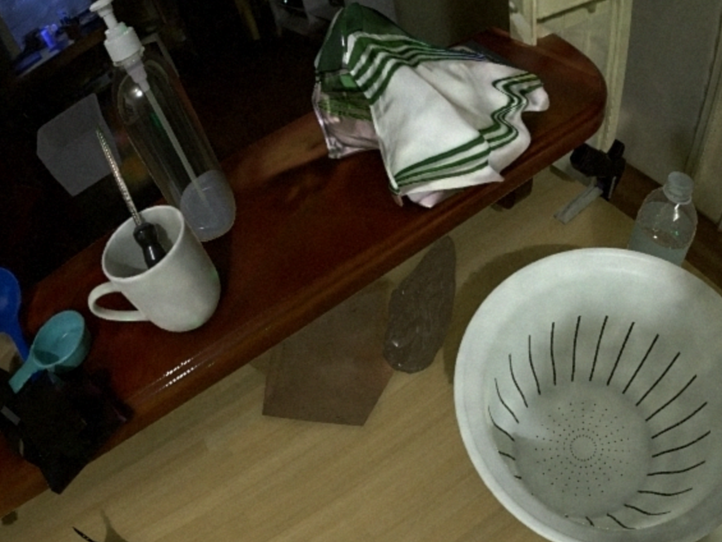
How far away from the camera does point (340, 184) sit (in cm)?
50.5

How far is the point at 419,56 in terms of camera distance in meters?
0.469

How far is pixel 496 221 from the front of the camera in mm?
639

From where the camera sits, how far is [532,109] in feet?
1.651

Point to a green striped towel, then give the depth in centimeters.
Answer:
(369, 77), 35.7 centimeters

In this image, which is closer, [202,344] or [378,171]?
[202,344]

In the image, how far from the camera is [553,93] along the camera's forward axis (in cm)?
54.2

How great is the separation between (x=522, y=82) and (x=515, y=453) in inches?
16.10

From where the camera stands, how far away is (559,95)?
0.539 m

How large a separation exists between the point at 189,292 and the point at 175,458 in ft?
0.850

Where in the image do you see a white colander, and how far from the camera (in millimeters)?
(599, 432), 425 millimeters

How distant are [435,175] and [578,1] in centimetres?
46.5

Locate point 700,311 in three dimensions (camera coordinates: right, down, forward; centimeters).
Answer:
(29.7, 3.4, 33.9)

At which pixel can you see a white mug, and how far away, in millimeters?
(191, 292), 377 millimeters

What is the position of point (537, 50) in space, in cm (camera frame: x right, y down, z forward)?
(26.4, -32.7, 61.9)

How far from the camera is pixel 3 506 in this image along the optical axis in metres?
0.350

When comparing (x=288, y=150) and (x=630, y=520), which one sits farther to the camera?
(x=288, y=150)

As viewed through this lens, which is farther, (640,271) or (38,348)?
(38,348)

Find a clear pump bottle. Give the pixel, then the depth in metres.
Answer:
(168, 125), 0.382 metres

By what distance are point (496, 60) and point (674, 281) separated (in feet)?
1.326

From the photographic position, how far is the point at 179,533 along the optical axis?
1.468 ft

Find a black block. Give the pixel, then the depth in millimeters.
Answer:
(59,439), 317 millimeters
